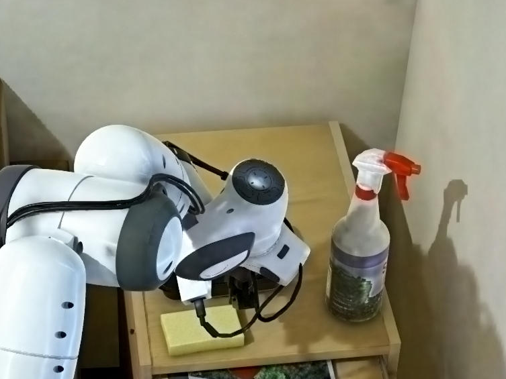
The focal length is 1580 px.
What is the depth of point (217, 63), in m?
2.64
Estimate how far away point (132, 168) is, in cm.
168.5
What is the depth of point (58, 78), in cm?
261.3
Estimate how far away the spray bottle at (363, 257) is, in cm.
238.4
